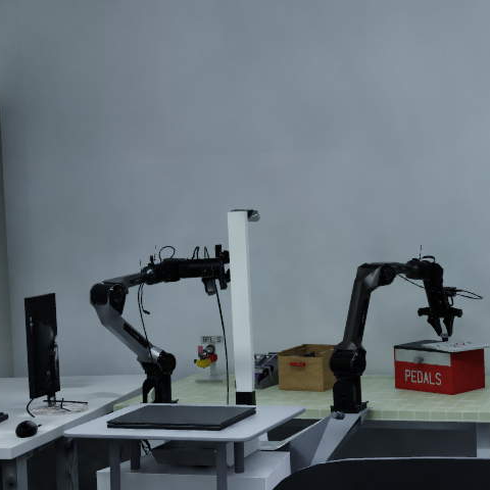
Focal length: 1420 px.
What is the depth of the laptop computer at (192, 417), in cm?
373.4
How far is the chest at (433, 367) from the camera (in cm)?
446.5
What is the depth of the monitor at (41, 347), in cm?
428.9
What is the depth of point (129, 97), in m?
4.915
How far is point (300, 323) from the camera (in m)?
4.794
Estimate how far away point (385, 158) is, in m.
4.665
